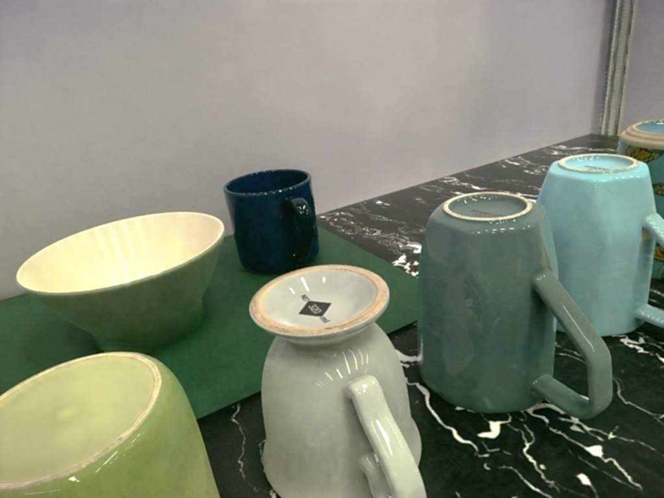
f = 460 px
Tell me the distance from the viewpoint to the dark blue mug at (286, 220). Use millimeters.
Around 441 millimetres

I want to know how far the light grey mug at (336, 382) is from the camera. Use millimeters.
Around 205 millimetres

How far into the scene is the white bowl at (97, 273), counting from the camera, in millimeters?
Around 414 millimetres

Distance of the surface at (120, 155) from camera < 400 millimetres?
No

